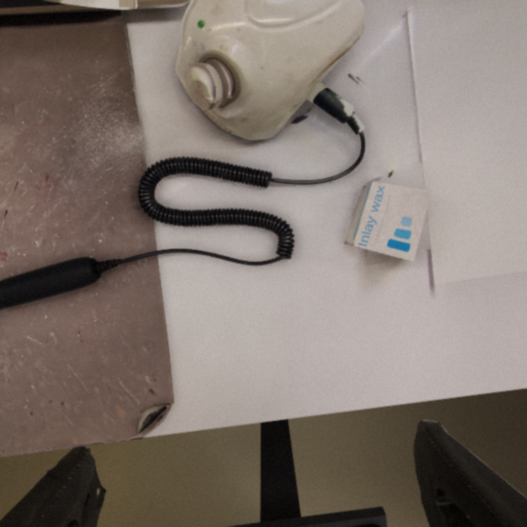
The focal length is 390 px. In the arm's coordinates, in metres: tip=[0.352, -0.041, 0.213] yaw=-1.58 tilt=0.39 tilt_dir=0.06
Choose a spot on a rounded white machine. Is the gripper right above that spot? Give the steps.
Rounded white machine: at (276, 62)
Spot straight below the gripper: (261, 284)
Error right in the image ≈ 0.022 m
Error up in the image ≈ 0.175 m
Image right, in the arm's axes = (cos(yaw), sin(yaw)) = (cos(-1.58), sin(-1.58)) = (-0.009, -1.000)
Image up, in the arm's axes = (-sin(yaw), cos(yaw)) = (1.000, -0.009)
Move = error right × image right + error up × image up = 0.022 × (-0.009, -1.000) + 0.175 × (1.000, -0.009) = (0.175, -0.024) m
Target = tip + move = (0.352, -0.041) + (0.175, -0.024) = (0.527, -0.065) m
Distance to move = √(0.175² + (-0.024)²) = 0.177 m
Lined up (within 0.02 m)? 0.177 ≥ 0.02, so no
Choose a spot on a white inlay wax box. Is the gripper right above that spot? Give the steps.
White inlay wax box: at (374, 220)
Spot straight below the gripper: (261, 284)
Error right in the image ≈ 0.096 m
Error up in the image ≈ 0.055 m
Image right, in the arm's axes = (cos(yaw), sin(yaw)) = (cos(-1.58), sin(-1.58)) = (-0.009, -1.000)
Image up, in the arm's axes = (-sin(yaw), cos(yaw)) = (1.000, -0.009)
Move = error right × image right + error up × image up = 0.096 × (-0.009, -1.000) + 0.055 × (1.000, -0.009) = (0.054, -0.096) m
Target = tip + move = (0.352, -0.041) + (0.054, -0.096) = (0.406, -0.137) m
Distance to move = √(0.054² + (-0.096)²) = 0.110 m
Lined up (within 0.02 m)? 0.110 ≥ 0.02, so no
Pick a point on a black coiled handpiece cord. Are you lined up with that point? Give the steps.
Black coiled handpiece cord: at (240, 175)
Spot straight below the gripper: (261, 284)
Error right in the image ≈ -0.012 m
Error up in the image ≈ 0.101 m
Image right, in the arm's axes = (cos(yaw), sin(yaw)) = (cos(-1.58), sin(-1.58)) = (-0.009, -1.000)
Image up, in the arm's axes = (-sin(yaw), cos(yaw)) = (1.000, -0.009)
Move = error right × image right + error up × image up = -0.012 × (-0.009, -1.000) + 0.101 × (1.000, -0.009) = (0.101, 0.011) m
Target = tip + move = (0.352, -0.041) + (0.101, 0.011) = (0.453, -0.030) m
Distance to move = √(0.101² + 0.011²) = 0.102 m
Lined up (within 0.02 m)? 0.102 ≥ 0.02, so no
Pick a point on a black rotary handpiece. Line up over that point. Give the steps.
Black rotary handpiece: at (17, 289)
Spot straight below the gripper: (261, 284)
Error right in the image ≈ -0.209 m
Error up in the image ≈ 0.012 m
Image right, in the arm's axes = (cos(yaw), sin(yaw)) = (cos(-1.58), sin(-1.58)) = (-0.009, -1.000)
Image up, in the arm's axes = (-sin(yaw), cos(yaw)) = (1.000, -0.009)
Move = error right × image right + error up × image up = -0.209 × (-0.009, -1.000) + 0.012 × (1.000, -0.009) = (0.014, 0.209) m
Target = tip + move = (0.352, -0.041) + (0.014, 0.209) = (0.366, 0.168) m
Distance to move = √(0.014² + 0.209²) = 0.209 m
Lined up before the move (within 0.02 m)? 0.209 ≥ 0.02, so no
